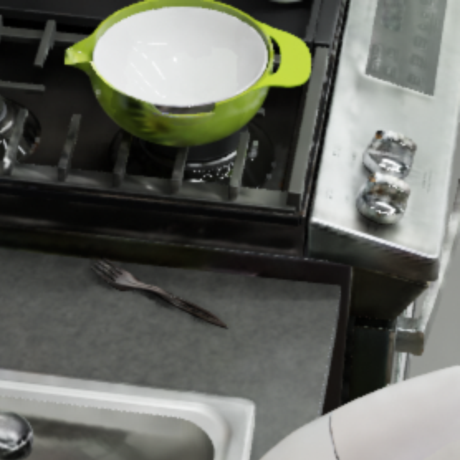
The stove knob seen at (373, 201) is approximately 0.05 m in width.
